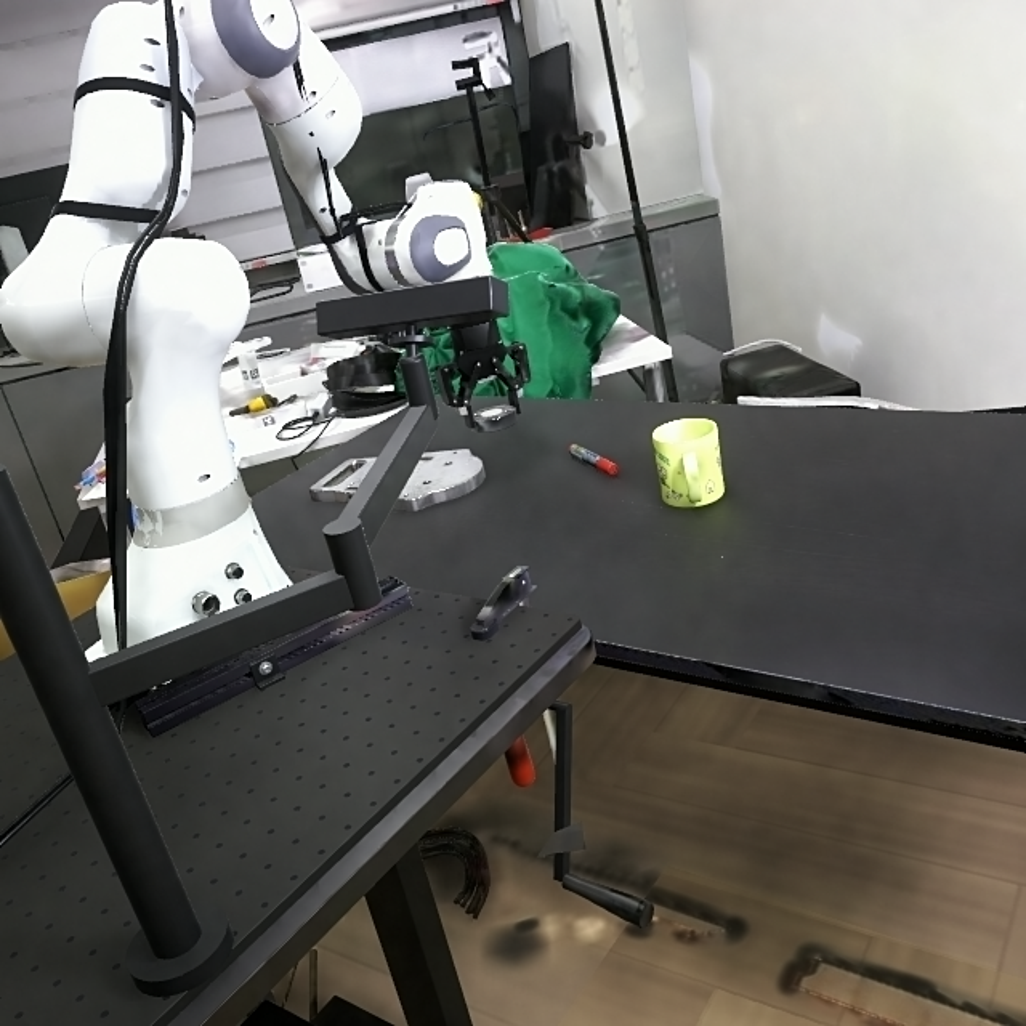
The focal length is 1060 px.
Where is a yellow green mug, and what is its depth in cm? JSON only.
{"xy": [698, 454], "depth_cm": 138.2}
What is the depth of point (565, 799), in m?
1.026
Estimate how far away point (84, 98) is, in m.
1.001
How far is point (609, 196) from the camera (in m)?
3.366
